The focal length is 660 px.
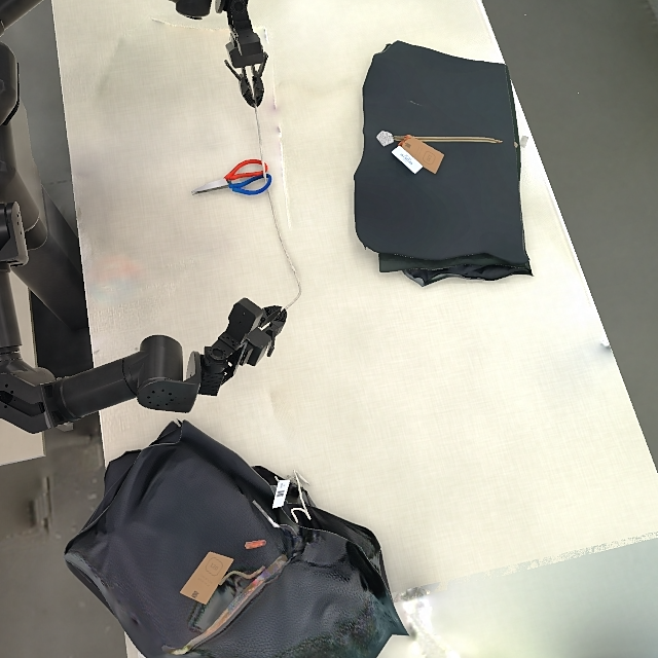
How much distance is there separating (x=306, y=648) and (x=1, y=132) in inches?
43.22

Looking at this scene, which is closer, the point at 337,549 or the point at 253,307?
the point at 253,307

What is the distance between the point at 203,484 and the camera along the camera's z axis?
132.8 cm

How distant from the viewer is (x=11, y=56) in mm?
1168

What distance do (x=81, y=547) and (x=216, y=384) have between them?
1.443 feet

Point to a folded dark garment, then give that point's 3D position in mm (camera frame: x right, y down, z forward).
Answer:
(446, 121), at (302, -532, 1698)

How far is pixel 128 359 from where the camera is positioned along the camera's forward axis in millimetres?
1155

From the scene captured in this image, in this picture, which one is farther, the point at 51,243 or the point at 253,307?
the point at 51,243

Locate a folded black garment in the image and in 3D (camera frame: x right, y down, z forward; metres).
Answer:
(171, 533), at (-0.310, 0.401, 1.299)

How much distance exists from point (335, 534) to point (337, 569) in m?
0.069

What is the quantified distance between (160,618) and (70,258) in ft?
3.044

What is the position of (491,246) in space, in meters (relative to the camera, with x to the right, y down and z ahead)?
(0.391, -0.199, 1.587)

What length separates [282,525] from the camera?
1.308 metres

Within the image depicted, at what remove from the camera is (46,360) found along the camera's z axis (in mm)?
2030

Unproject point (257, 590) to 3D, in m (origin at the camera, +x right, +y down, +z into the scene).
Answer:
(-0.138, 0.505, 1.277)

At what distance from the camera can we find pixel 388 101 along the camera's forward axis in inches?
67.45

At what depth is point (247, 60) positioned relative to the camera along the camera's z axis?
1.563m

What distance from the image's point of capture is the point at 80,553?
128.8cm

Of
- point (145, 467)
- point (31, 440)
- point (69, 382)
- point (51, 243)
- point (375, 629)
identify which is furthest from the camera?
point (31, 440)
